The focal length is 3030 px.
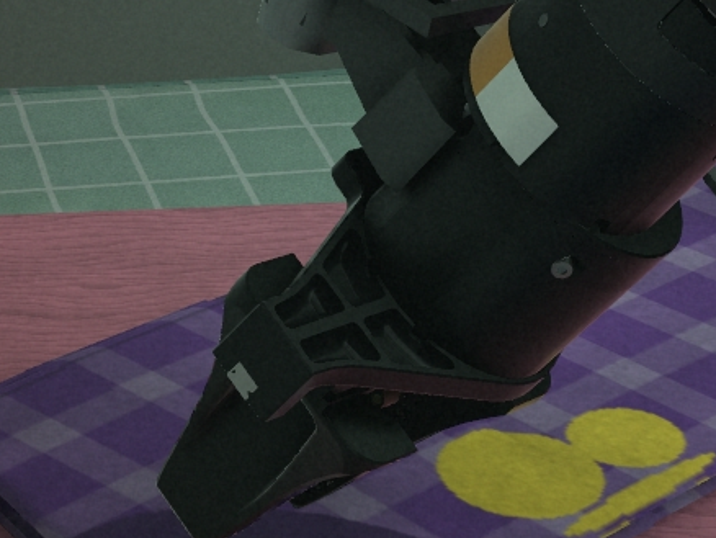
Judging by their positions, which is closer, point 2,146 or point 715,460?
point 715,460

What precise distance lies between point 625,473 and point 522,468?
0.029 metres

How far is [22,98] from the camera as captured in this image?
135.4 cm

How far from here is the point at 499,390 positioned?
0.699m

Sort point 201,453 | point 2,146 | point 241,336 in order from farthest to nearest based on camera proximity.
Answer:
point 2,146 > point 201,453 > point 241,336

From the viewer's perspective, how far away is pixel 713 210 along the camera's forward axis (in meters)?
1.020

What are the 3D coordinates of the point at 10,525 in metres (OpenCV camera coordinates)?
(-0.095, 0.070, 0.829)

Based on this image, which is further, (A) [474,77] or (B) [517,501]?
(B) [517,501]

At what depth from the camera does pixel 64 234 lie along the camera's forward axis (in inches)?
39.84

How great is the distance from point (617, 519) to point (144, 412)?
0.451ft

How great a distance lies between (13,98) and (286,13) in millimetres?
658

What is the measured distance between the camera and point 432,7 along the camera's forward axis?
0.685 metres

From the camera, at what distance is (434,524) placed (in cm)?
82.2

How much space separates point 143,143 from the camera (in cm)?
131.1

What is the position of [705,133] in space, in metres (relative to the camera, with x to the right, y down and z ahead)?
(0.075, -0.029, 0.650)

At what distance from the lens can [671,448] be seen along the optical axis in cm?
86.7

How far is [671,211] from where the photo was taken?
69.6 centimetres

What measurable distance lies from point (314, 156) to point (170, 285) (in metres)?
0.331

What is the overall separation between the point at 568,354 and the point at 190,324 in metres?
0.114

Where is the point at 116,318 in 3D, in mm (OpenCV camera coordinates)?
(-76, 15, 956)

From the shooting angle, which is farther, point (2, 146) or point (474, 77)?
point (2, 146)

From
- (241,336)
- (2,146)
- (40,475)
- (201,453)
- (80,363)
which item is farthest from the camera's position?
(2,146)

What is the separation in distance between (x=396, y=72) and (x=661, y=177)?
0.239 ft
